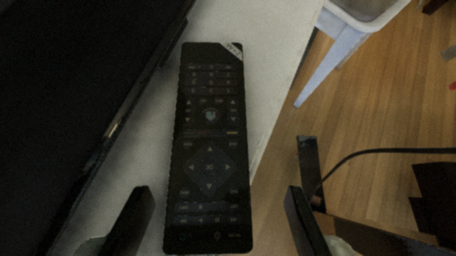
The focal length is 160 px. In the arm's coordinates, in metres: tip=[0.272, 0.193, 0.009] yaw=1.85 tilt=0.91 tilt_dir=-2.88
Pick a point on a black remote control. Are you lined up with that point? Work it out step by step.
Black remote control: at (221, 153)
Spot straight below the gripper: (220, 177)
Offset right in the image ≈ 0.002 m
Offset up in the image ≈ 0.016 m
Image right, in the arm's axes = (cos(yaw), sin(yaw)) = (cos(1.85), sin(1.85)) = (-0.276, 0.961)
Image up, in the arm's axes = (-sin(yaw), cos(yaw)) = (-0.961, -0.276)
Move = offset right * image right + offset up * image up = 0.002 * (-0.276, 0.961) + 0.016 * (-0.961, -0.276) = (-0.016, -0.002) m
Goal = tip + move = (0.272, 0.193) + (-0.016, -0.002) = (0.256, 0.191) m
Distance to move = sqrt((-0.016)^2 + (-0.002)^2) = 0.016 m
Lined up (within 0.02 m)? 0.016 < 0.02, so yes
